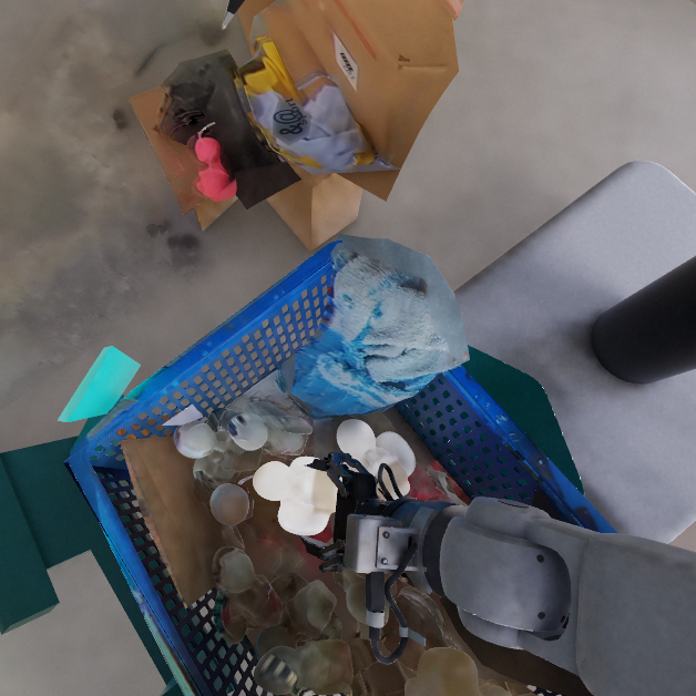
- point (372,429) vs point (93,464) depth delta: 16 cm
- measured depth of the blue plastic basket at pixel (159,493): 67 cm
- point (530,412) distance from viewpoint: 88 cm
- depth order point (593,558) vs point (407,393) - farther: Point (407,393)
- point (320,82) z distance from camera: 96 cm
